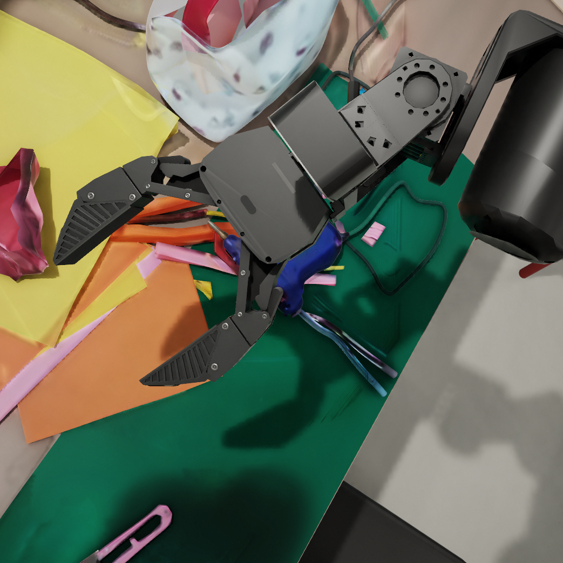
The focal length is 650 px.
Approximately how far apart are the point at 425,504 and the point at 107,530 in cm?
108.0

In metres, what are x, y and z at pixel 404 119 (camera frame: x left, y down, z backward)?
(-0.069, -0.091, -0.365)

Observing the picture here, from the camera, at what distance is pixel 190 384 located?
2.279 feet

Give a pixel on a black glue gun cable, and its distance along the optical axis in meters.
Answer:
[445, 222], 0.820 meters

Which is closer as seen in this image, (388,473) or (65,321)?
(65,321)

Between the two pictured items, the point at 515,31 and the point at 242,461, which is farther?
the point at 242,461

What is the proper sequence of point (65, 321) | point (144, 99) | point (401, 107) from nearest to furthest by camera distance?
1. point (401, 107)
2. point (65, 321)
3. point (144, 99)

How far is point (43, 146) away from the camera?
27.16 inches

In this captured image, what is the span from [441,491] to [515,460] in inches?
9.08

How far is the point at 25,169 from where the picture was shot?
2.053ft

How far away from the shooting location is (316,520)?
0.707 m

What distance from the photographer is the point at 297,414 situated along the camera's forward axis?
724mm

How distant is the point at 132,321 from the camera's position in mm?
691

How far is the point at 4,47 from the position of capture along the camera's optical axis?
696 millimetres

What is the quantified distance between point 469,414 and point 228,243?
3.691 ft

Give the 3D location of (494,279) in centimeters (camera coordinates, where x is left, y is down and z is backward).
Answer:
(-57.3, -0.4, -172.2)

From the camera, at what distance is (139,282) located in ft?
2.293

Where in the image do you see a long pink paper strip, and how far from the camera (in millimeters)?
(38, 372), 654 millimeters

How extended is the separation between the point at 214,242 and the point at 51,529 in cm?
33.8

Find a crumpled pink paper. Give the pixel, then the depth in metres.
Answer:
(4, 229), 0.644 metres
